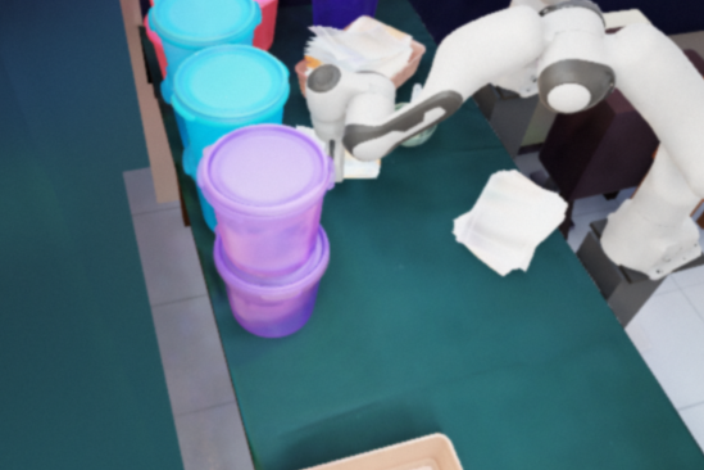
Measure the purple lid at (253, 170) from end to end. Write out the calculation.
Physical span: about 20.9 cm
Edges: (201, 170), (330, 170)
Span in pixels = 330 - 201 = 129 px
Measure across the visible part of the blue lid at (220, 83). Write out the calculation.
Physical span: about 20.7 cm
Edges: (173, 83), (288, 83)
Span in pixels = 288 - 173 = 115 px
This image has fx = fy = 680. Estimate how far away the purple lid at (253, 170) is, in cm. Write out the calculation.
Depth = focal length * physical span / span in pixels = 680 * 20.9 / 129 = 110.2 cm
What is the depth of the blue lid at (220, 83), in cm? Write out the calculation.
Depth = focal length * physical span / span in pixels = 680 * 20.7 / 115 = 122.4 cm
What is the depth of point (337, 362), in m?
1.33
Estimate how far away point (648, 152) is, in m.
2.21
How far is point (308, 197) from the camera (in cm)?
107.0
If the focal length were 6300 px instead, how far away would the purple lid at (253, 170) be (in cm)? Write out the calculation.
Depth = focal length * physical span / span in pixels = 6300 * 20.9 / 129 = 1020.7 cm
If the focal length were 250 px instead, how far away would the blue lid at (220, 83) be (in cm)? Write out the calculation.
Depth = focal length * physical span / span in pixels = 250 * 20.7 / 115 = 45.0 cm
